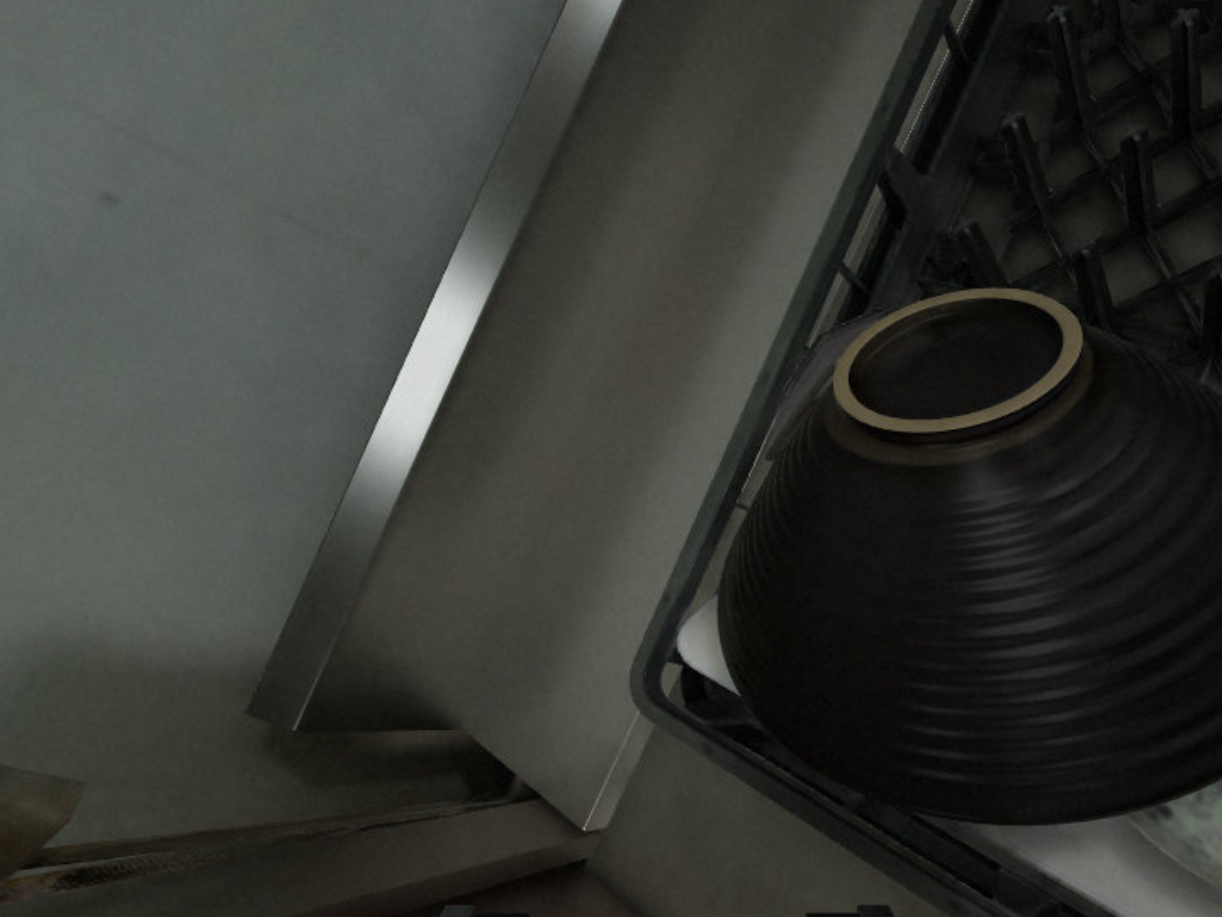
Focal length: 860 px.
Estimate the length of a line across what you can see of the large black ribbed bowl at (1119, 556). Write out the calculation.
Physical size ≈ 17.7 cm
Opposite edges: (911, 811), (1177, 367)
Size in pixels = √((1177 - 911)² + (811 - 367)²) = 518 px
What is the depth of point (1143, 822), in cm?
28.3
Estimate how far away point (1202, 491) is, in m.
0.270
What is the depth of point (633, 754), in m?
0.524
